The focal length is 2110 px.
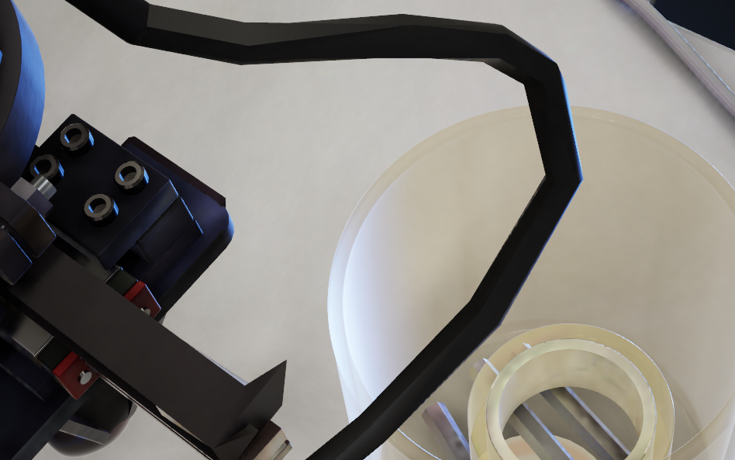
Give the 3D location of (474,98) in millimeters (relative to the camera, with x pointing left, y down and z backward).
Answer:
(-25, -31, -499)

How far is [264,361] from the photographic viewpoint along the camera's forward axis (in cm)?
46.8

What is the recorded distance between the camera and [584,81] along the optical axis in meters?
0.500

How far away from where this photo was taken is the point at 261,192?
1.608ft

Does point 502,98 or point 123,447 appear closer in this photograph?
point 123,447

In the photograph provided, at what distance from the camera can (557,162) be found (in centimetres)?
25.9

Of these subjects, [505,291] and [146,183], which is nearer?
[505,291]

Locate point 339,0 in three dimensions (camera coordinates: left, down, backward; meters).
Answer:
(0.007, -0.056, -0.517)

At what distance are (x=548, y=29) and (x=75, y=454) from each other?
166mm

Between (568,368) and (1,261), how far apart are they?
0.526ft

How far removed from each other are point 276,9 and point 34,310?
0.210 meters

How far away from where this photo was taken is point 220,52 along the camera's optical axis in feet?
0.754

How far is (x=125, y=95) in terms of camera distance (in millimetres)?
507

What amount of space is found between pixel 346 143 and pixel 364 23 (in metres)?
0.257

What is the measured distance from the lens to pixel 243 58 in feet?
0.759

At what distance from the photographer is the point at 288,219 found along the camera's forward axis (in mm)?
486

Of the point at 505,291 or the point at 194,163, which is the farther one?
the point at 194,163
